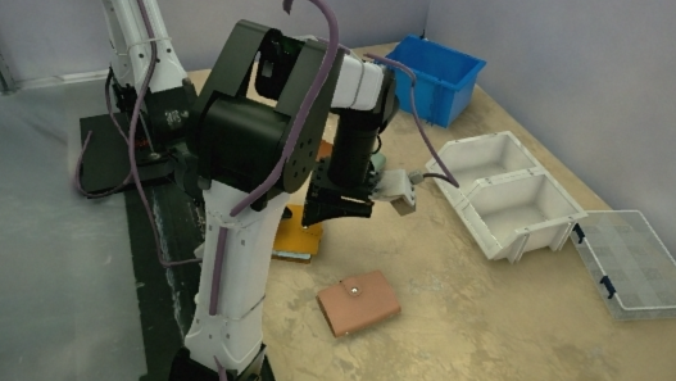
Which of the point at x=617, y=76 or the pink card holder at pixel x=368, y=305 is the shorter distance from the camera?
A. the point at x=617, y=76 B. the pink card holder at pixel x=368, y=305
B
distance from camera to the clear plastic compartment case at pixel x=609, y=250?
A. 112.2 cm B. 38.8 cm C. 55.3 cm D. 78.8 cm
D
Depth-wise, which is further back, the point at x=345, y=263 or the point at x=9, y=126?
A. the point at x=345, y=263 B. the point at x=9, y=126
B
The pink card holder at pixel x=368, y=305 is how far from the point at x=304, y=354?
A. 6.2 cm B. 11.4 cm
B
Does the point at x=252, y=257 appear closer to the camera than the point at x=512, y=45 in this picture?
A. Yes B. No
A
